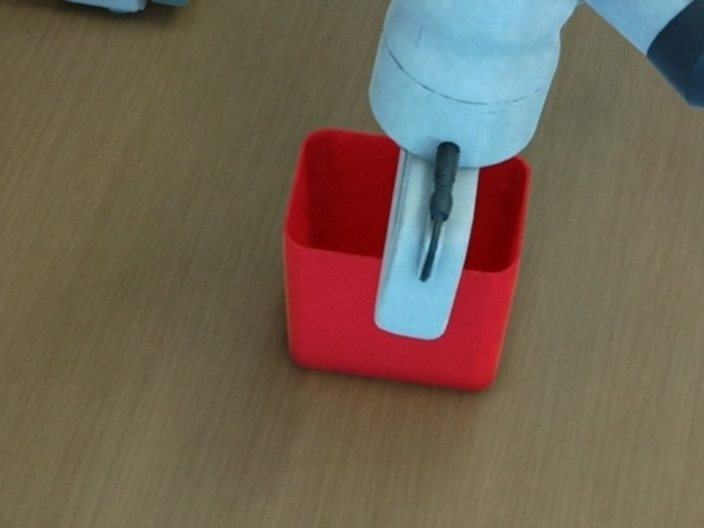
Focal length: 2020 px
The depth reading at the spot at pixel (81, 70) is 4.5 ft.
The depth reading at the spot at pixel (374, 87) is 3.3 ft.
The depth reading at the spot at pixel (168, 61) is 4.6 ft.
